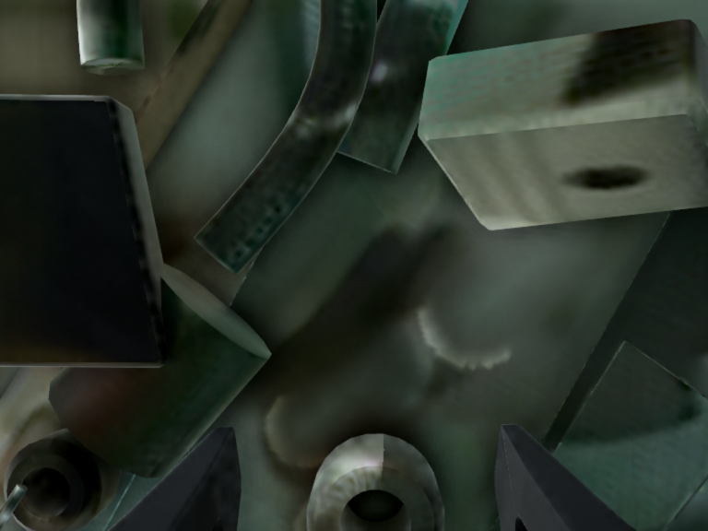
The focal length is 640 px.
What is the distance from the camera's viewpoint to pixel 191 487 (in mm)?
86

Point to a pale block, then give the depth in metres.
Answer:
(517,106), 0.088 metres

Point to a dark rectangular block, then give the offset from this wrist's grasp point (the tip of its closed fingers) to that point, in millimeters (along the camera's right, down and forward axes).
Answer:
(100, 228), offset (-41, -38, -14)

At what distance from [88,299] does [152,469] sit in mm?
30

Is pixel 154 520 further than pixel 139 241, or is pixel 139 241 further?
pixel 139 241

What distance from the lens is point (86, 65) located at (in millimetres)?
102

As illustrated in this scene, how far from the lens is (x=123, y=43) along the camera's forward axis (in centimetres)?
10.0

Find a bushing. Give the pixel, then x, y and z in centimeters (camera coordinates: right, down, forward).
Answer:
(332, 486), at (-0.4, 3.7, 10.9)

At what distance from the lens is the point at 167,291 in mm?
103

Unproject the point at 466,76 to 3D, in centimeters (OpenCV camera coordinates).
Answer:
(1.6, -2.8, 9.4)

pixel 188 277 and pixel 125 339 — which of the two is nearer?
pixel 125 339

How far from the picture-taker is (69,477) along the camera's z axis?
11.3 centimetres

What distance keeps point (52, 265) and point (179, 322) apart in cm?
2.1

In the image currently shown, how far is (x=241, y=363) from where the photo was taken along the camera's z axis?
0.106m

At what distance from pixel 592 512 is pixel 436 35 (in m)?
0.081

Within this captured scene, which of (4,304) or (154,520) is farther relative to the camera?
(4,304)

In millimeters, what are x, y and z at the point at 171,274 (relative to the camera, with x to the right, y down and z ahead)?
(-32, 2, 114)

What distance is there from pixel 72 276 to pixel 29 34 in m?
0.046

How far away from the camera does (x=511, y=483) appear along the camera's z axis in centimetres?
10.1

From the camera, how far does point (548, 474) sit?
8.8 centimetres
